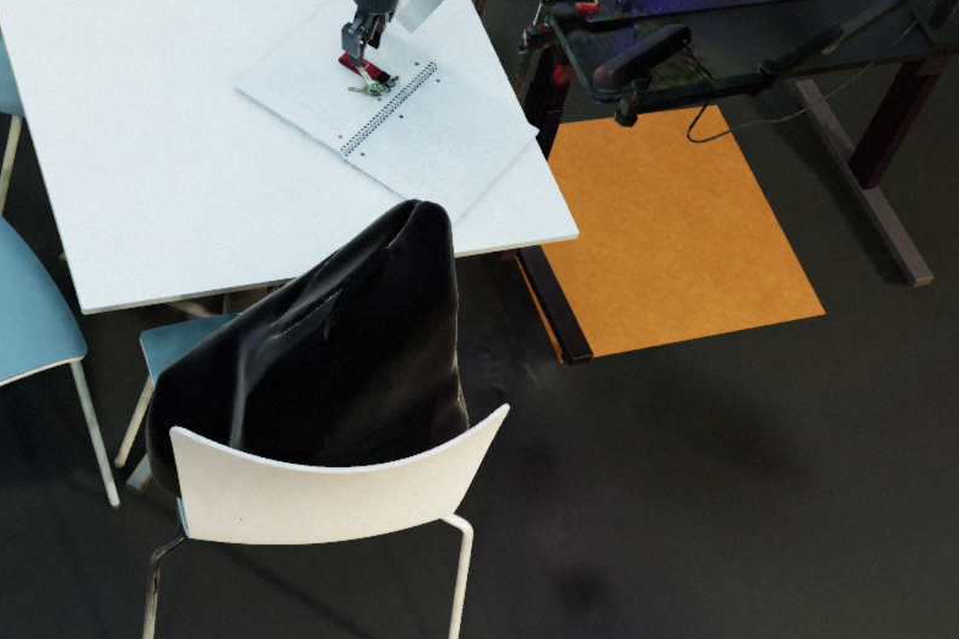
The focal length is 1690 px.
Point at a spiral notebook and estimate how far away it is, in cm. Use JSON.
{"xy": [424, 155], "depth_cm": 264.0}
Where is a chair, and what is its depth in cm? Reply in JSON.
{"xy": [373, 507], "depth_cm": 239.4}
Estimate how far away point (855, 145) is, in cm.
400.2
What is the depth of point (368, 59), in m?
2.71
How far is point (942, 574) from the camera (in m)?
3.36
